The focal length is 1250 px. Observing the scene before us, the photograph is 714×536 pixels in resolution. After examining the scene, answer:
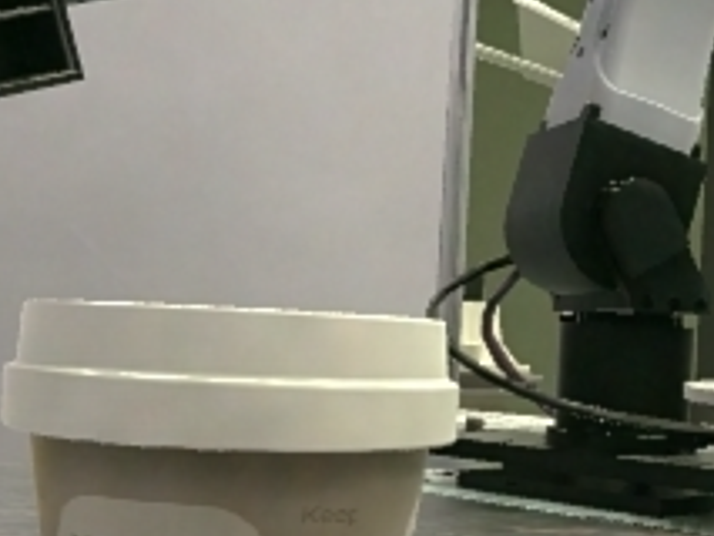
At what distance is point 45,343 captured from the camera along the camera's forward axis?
0.170m

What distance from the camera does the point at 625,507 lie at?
0.549 meters

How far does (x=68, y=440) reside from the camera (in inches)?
6.64

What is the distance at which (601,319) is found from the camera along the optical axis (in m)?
0.559

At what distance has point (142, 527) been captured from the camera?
0.536 feet

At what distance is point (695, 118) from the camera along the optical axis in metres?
0.558

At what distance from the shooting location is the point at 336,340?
0.164 m

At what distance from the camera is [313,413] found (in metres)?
0.160

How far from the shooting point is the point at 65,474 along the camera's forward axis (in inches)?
6.68
